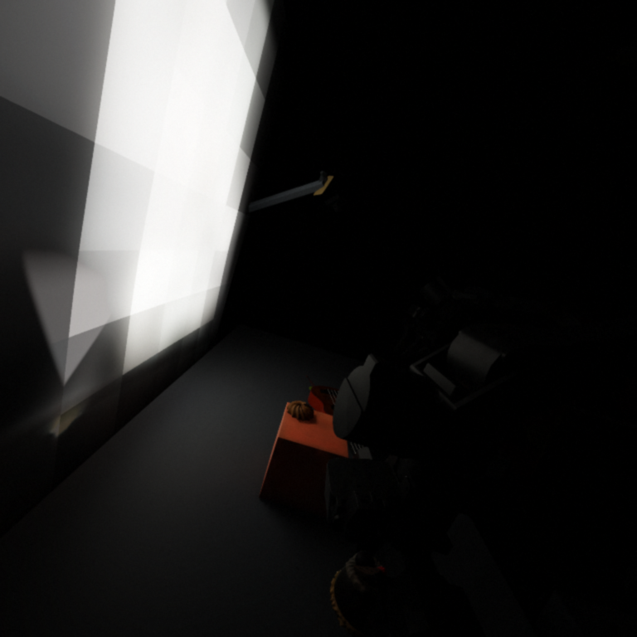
distance camera the swirl cookie seen at (296, 410)
Give it in meters. Number only.
0.48

The point at (230, 430) is how far from the camera? Give it in meters. Number only.
0.57

Depth reading at the point at (501, 172)? Give it in meters. Number only.
1.24

